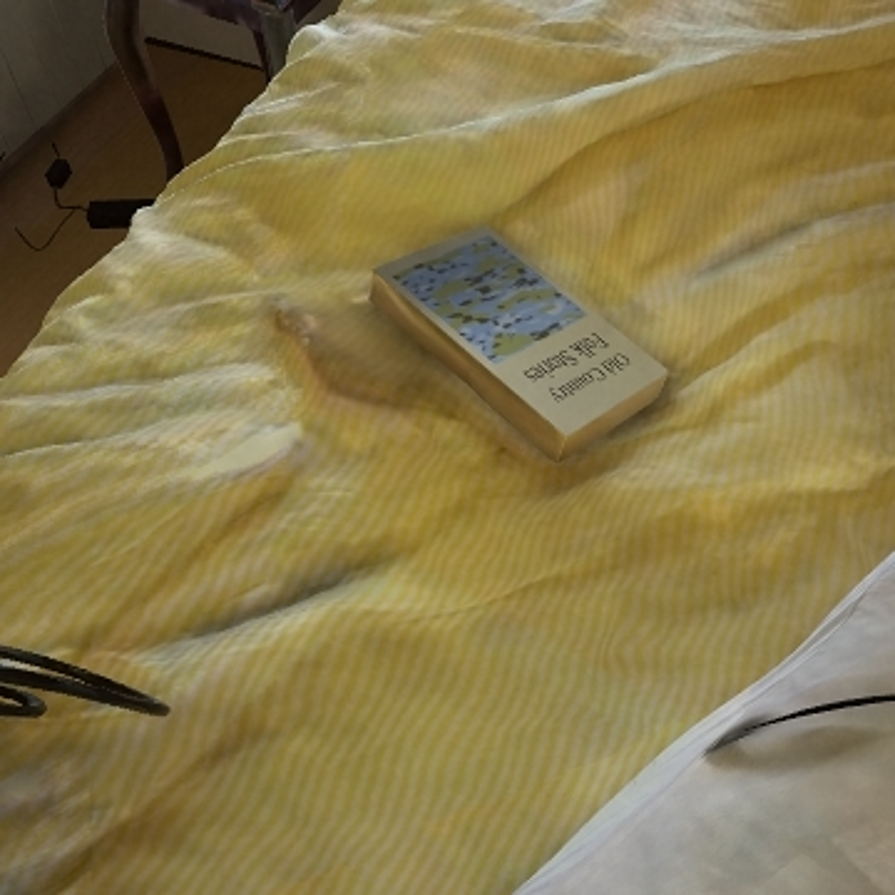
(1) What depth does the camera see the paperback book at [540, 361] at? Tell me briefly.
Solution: About 71 centimetres from the camera.
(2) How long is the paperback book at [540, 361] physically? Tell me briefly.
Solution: 20 centimetres, roughly.
